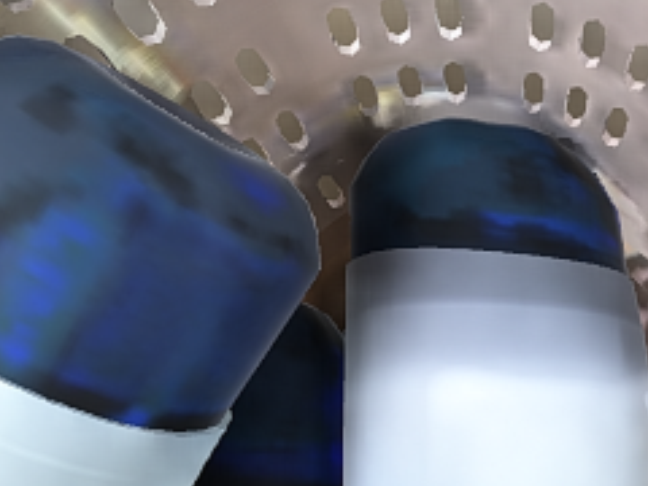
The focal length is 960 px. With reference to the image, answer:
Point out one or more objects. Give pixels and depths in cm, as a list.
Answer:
- banded roll (503, 468): 12.7 cm

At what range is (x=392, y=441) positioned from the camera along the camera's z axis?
5.33 inches

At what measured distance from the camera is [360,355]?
147mm

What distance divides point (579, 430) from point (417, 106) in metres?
0.063

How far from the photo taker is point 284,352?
0.492 feet

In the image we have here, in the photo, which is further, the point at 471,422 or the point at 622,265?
the point at 622,265

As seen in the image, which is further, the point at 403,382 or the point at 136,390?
the point at 403,382

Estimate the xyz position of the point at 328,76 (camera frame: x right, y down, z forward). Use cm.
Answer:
(0.1, -2.6, 15.6)

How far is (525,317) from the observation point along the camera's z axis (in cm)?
13.5

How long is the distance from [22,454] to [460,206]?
6.9 centimetres

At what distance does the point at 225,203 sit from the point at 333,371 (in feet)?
0.168

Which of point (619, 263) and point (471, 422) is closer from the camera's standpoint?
point (471, 422)

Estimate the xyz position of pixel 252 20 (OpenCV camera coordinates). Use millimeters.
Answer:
(-9, -31, 144)

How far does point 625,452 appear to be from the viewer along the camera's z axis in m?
0.132

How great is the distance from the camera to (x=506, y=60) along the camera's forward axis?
152mm

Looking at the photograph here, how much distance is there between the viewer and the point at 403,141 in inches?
6.16

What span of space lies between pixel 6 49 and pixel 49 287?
0.092 feet

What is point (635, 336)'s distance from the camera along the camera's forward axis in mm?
145
